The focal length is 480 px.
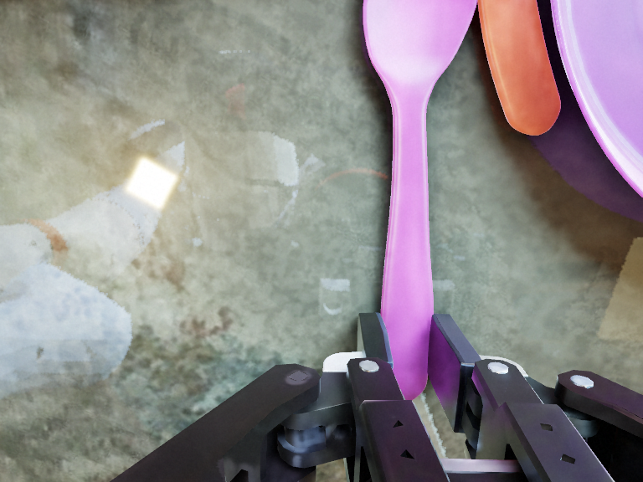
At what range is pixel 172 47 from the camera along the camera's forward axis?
0.142m

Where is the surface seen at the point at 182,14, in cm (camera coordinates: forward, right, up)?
(14.0, -4.1, 6.6)

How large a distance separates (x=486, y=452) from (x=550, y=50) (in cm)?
11.6

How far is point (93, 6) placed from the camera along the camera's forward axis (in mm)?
139

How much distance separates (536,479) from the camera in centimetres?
8.0

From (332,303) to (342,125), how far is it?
0.195 feet

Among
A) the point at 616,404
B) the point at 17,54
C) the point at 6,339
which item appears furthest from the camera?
the point at 6,339

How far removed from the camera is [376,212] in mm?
156

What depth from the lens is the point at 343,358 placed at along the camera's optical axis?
13.6cm

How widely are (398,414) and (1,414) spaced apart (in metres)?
0.157

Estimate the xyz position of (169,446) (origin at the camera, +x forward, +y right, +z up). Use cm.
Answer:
(8.9, -2.8, -3.8)

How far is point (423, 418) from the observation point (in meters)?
0.176

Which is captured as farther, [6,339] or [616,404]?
[6,339]

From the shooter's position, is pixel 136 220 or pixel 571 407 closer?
pixel 571 407

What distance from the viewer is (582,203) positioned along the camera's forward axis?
156mm

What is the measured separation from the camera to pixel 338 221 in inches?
6.16

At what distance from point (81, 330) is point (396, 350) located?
10.9cm

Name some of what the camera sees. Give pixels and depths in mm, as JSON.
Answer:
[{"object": "orange-red knife", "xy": [514, 78], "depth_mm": 139}, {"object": "purple spoon", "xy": [434, 27], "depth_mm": 138}]
